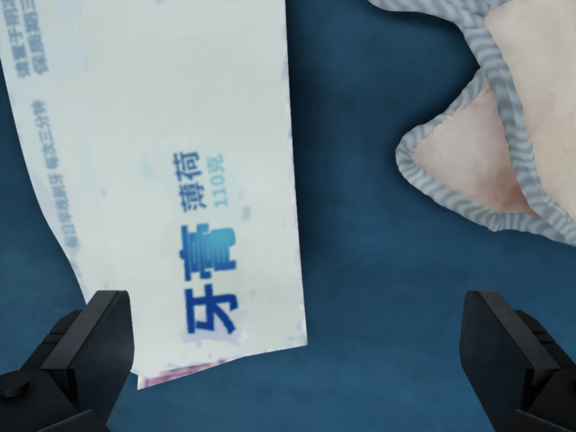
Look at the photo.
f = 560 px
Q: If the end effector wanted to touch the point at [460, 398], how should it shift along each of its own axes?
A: Right by 7.1 centimetres / down by 7.8 centimetres / forward by 6.9 centimetres.
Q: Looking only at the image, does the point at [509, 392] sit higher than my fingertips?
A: No.
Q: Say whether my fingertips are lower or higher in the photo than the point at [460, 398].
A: Higher.
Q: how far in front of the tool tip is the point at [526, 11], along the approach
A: 3.9 centimetres.
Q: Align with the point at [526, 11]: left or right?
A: Right.
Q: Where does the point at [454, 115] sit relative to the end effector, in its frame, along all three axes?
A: Right by 5.5 centimetres / up by 4.4 centimetres / forward by 6.0 centimetres.
